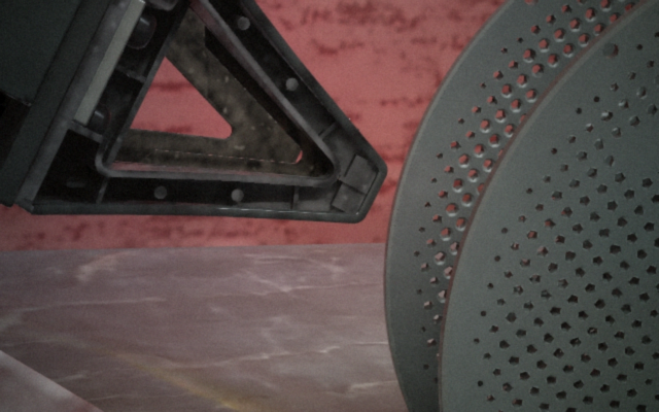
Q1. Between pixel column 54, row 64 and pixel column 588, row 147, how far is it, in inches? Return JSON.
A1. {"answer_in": 4.8}

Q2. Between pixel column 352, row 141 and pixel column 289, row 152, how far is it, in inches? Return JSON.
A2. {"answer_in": 2.1}

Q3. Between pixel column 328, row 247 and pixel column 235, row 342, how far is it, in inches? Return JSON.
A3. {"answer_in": 5.2}

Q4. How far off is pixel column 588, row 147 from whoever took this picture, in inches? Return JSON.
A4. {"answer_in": 17.1}

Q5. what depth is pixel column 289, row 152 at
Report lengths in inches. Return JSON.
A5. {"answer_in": 18.7}

